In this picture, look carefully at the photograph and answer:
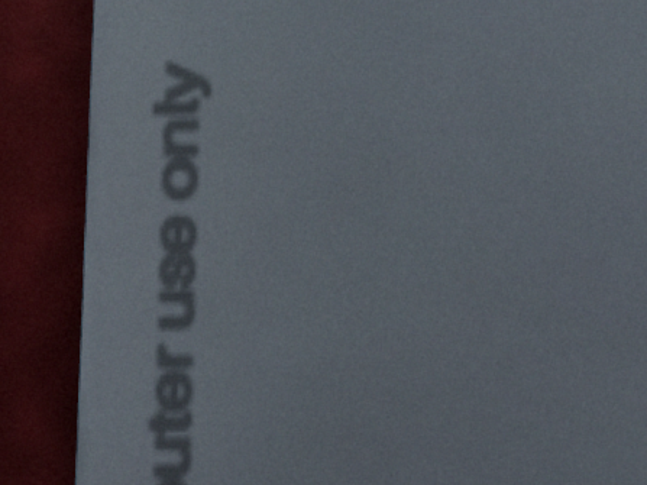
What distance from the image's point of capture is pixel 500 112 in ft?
0.385

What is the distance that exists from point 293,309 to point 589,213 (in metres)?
0.022

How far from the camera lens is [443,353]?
0.373ft

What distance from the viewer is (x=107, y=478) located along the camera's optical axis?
114 mm

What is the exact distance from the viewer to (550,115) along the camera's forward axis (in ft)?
0.383

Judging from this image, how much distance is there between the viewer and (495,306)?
114 mm

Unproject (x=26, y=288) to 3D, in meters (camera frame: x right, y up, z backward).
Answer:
(-0.024, -0.004, -0.141)

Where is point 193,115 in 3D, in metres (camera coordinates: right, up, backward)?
(-0.009, 0.009, -0.120)

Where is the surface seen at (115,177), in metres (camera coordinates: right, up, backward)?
(-0.015, 0.005, -0.119)

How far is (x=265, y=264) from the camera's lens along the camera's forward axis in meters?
0.117

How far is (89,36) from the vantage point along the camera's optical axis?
0.479 ft

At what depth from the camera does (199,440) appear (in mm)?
114

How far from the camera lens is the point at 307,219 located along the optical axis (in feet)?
0.384
